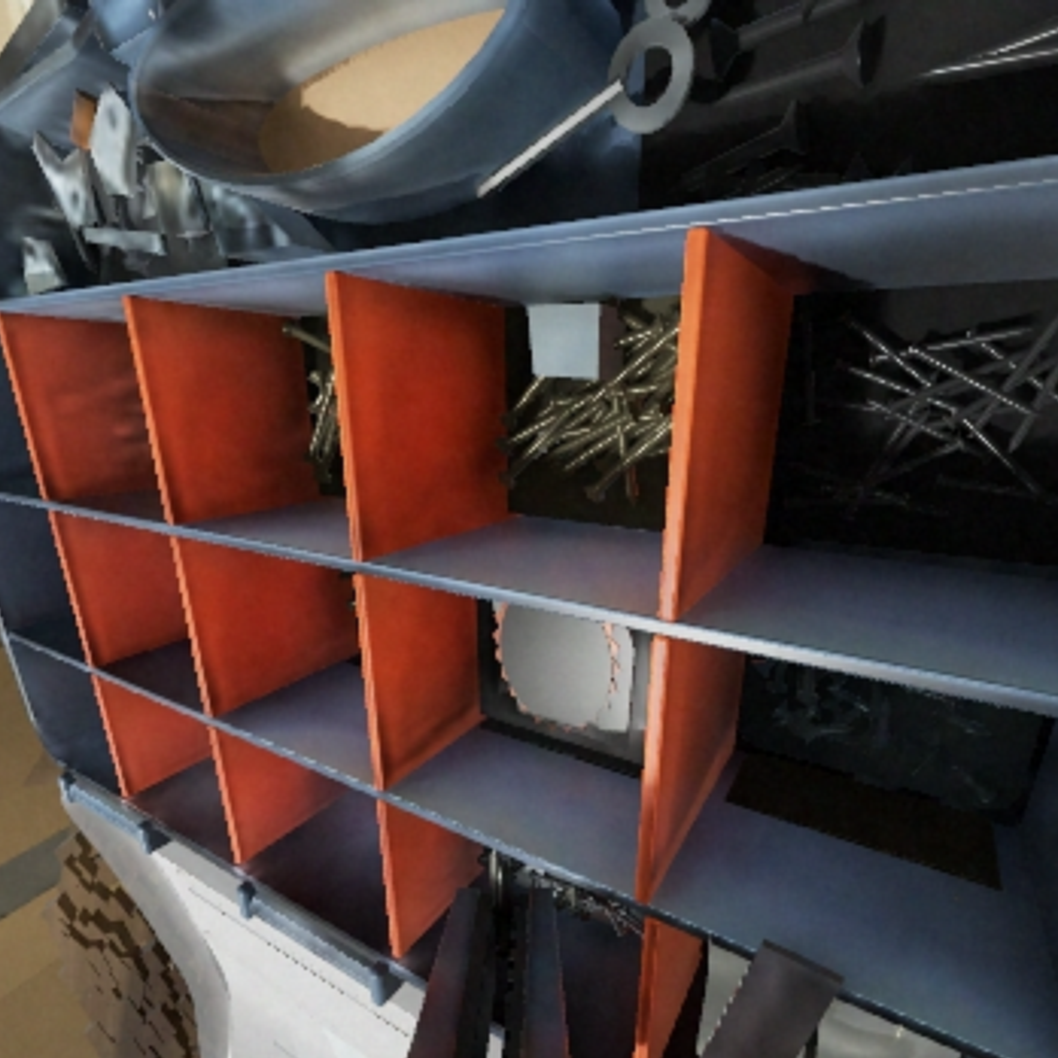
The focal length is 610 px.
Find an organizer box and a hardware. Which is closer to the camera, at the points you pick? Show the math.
Organizer box: pixel (293, 791), depth ≈ 17.8 cm
Hardware: pixel (892, 457), depth ≈ 10.6 cm
Compare the depths: 10.6 < 17.8
Closer to the camera: hardware
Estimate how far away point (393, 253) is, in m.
0.087
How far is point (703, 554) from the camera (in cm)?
8.8
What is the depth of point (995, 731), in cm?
11.2
